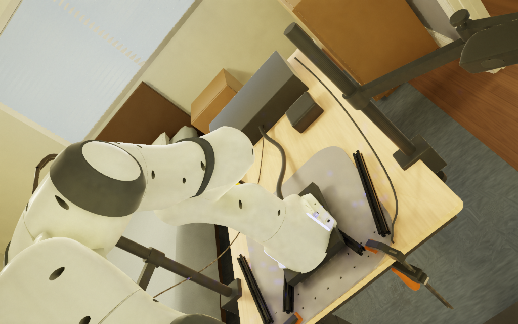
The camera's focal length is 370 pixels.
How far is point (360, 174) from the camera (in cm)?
93.1
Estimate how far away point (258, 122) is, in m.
1.481
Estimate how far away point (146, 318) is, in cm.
33.3
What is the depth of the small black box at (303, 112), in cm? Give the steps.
True size ≈ 12.1 cm
Endpoints: (291, 125), (316, 100)
Size in the image = √((316 - 291)² + (125 - 100)²) = 35 px
Distance from the camera = focal length × true size / size in the image = 370 × 12.1 / 35 = 127.9 cm
